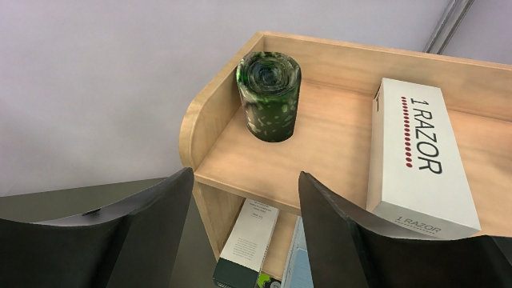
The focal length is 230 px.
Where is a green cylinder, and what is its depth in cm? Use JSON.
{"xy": [270, 86], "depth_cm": 22.2}
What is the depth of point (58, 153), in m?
0.593
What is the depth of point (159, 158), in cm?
66.2
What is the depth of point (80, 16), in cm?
38.8
